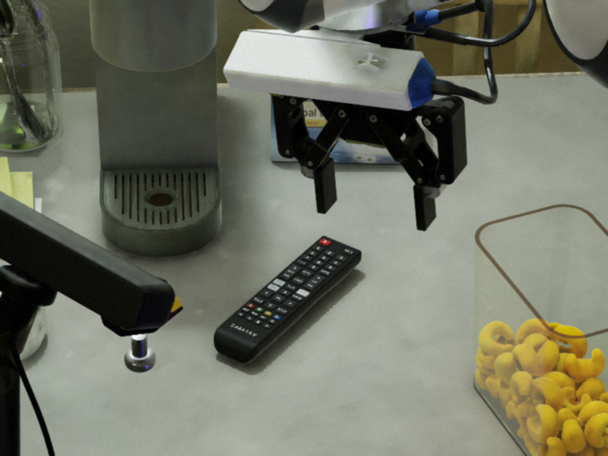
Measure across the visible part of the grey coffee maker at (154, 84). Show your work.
True size ≈ 10.6 cm
Endpoints: (95, 85), (216, 83)
Size in the image = √((216 − 95)² + (85 − 83)²) = 121 px
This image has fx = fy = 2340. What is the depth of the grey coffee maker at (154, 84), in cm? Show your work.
Depth = focal length × true size / size in the image = 2340 × 10.6 / 121 = 205.0 cm
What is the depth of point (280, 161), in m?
2.180
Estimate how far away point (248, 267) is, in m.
2.051
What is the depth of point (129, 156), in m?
2.111
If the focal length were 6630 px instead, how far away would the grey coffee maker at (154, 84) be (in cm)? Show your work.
Depth = focal length × true size / size in the image = 6630 × 10.6 / 121 = 580.8 cm
